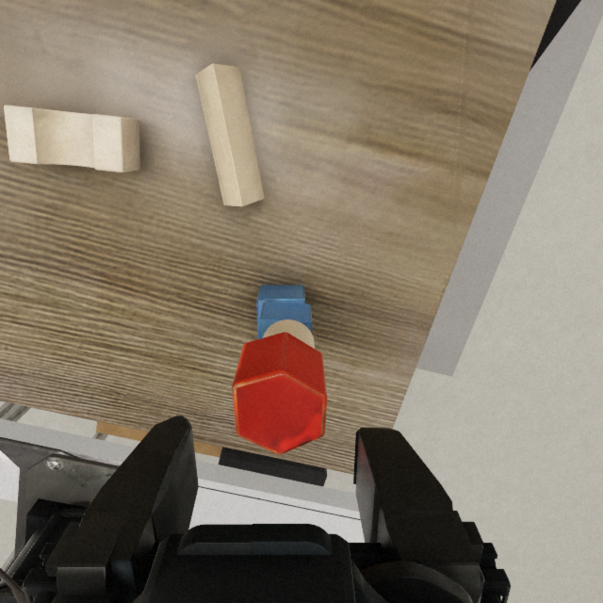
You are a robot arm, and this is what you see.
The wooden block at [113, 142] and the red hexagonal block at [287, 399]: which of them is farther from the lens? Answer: wooden block
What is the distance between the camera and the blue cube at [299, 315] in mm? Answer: 252
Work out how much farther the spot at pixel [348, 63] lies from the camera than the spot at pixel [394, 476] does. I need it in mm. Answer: 145
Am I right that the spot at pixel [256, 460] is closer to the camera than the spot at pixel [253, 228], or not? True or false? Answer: false
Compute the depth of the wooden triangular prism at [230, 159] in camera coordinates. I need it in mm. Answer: 251
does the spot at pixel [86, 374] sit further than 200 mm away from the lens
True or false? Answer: true
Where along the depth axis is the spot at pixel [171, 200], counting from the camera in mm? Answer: 279
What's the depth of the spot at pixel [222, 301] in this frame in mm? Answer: 301
